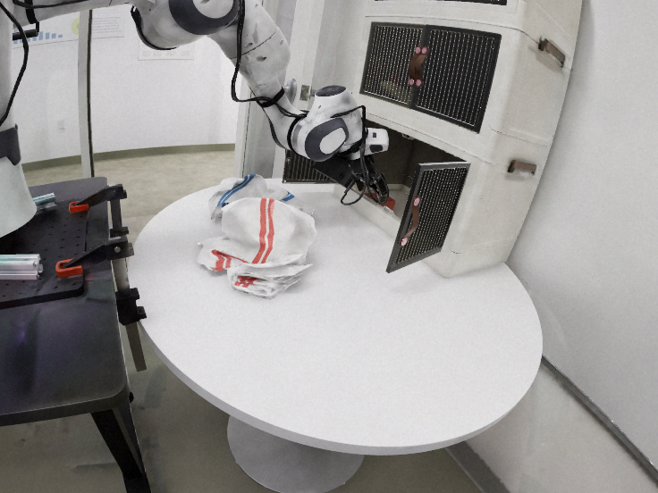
Q1. Which object lies further away from the lens, point <461, 296> or the white towel seen at <265, 246>?
A1. Point <461, 296>

Q2. What's the z-distance of point <629, 114> from the camera in centimeters?
A2. Roughly 57.1 centimeters

Q3. What's the depth to point <140, 390> in centimeters?
A3. Roughly 109.5 centimeters

Q4. Which one is farther, camera-wise: point <654, 177> or point <540, 477>?
A4. Point <540, 477>

Q5. How much is the distance from point <379, 452> to the white towel seen at <265, 246> in centimeters?
A5. Roughly 36.9 centimeters

Q6. Point <125, 252> — depth in centimeters?
A6. Roughly 40.7 centimeters

